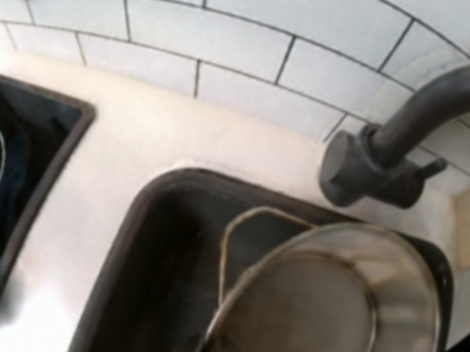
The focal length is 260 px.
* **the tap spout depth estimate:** 0.082 m
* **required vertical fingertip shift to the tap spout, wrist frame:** 0.096 m up
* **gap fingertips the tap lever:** 0.143 m
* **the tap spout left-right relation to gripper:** Right
